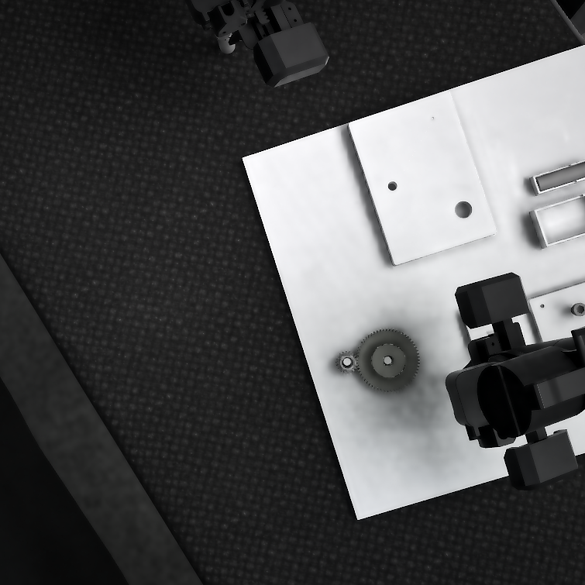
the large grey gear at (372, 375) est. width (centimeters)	5.9
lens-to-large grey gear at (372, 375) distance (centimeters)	102.0
